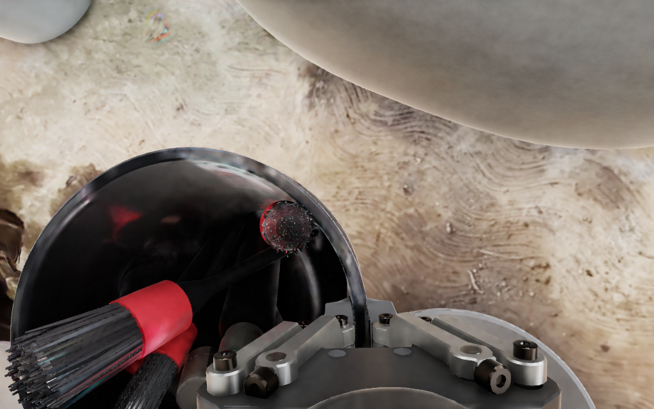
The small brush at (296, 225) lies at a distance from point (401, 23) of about 13.4 cm.
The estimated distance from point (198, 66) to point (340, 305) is 37.9 cm.
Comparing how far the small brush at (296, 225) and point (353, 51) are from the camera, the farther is point (353, 51).
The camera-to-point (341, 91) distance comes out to 46.2 cm.
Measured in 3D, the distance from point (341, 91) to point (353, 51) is 16.2 cm.
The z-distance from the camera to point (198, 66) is 48.7 cm.
